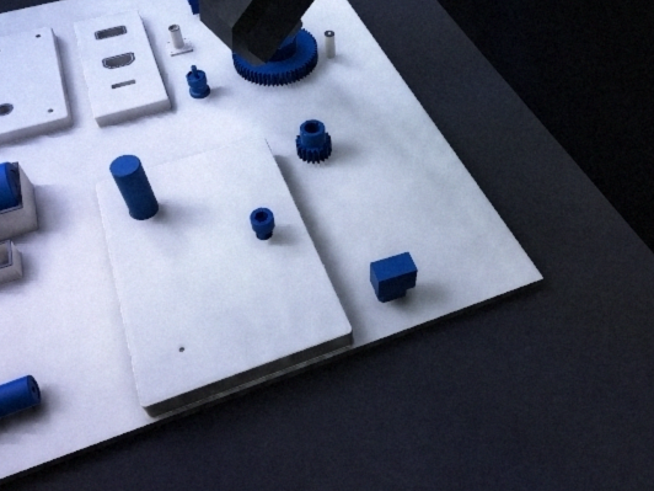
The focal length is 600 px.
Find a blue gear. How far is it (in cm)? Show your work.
Position in the image: (317, 138)
Edge pixels: (313, 119), (313, 163)
Size in pixels = 163 - 119 = 44 px
Physical size ≈ 2.7 cm
Depth = focal length × physical size / size in pixels = 600 × 2.7 / 44 = 36.8 cm
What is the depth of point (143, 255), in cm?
32.5
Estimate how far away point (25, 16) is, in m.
0.48
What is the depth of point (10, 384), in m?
0.28
